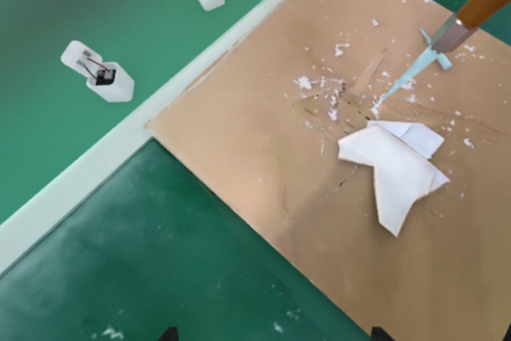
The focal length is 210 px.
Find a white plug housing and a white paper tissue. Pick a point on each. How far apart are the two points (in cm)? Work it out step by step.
White plug housing: pixel (106, 86), depth: about 22.7 cm
White paper tissue: pixel (397, 189), depth: about 21.5 cm
Difference in the image plane: about 32.4 cm
Depth difference = 22.7 - 21.5 = 1.2 cm
Straight-line distance = sqrt(difference in the image plane^2 + depth difference^2) = sqrt(32.4^2 + 1.2^2) = 32.4 cm
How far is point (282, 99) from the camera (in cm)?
24.6
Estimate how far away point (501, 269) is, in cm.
20.1
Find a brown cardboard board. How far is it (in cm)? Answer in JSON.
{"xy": [419, 292], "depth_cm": 19.5}
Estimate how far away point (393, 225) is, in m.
0.201
